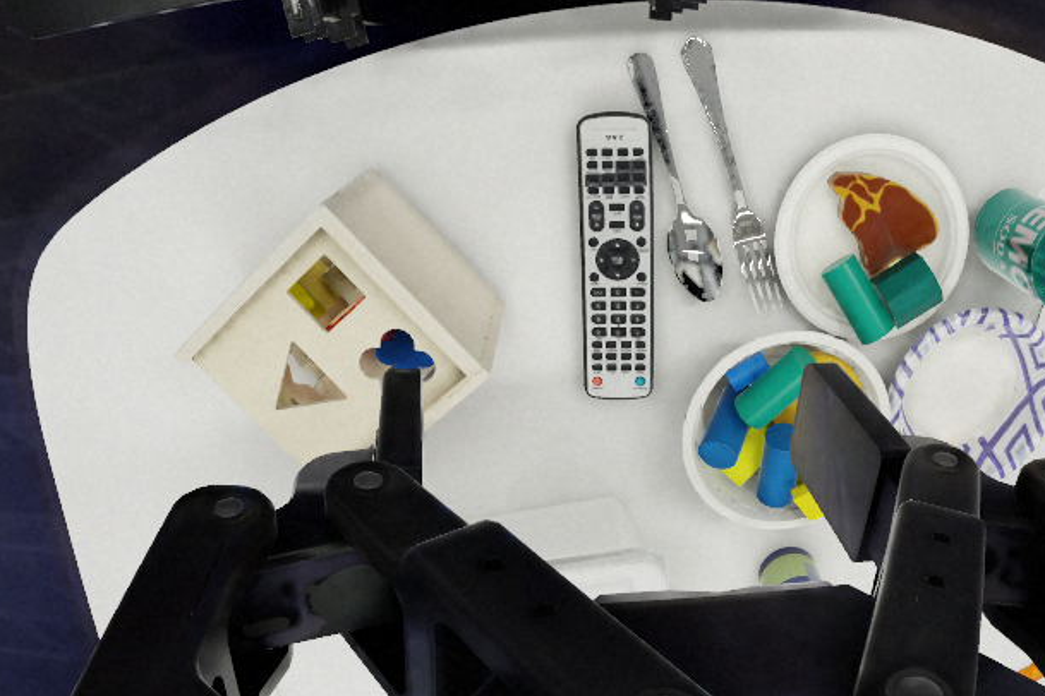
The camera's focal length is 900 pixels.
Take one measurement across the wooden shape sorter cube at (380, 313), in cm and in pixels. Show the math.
Actual size: about 18.1 cm
Edges: (264, 430), (450, 245)
Apparent size = sqrt((450 - 264)^2 + (430 - 245)^2) = 262 px
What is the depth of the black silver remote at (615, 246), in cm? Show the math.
Actual size: about 20.5 cm
Edges: (615, 111), (615, 399)
Apparent size = 399 - 111 = 288 px
Depth = focal length * actual size / apparent size = 900 * 20.5 / 288 = 64.1 cm
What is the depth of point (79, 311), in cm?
69.5
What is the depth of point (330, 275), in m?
0.61
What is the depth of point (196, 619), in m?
0.09
